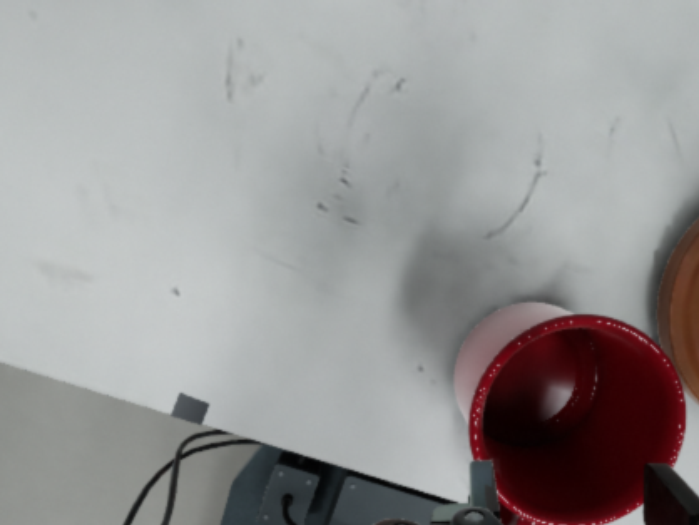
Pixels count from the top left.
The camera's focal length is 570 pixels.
I need the offset from my fingertips to the point at (116, 228) along my own left/right, up/down and forward/back axes.
Answer:
8.8 inches to the left; 3.5 inches up; 4.6 inches forward
How far forward, along the gripper's axis, is the point at (551, 460) from the tips of the jaws?
Answer:
4.9 inches
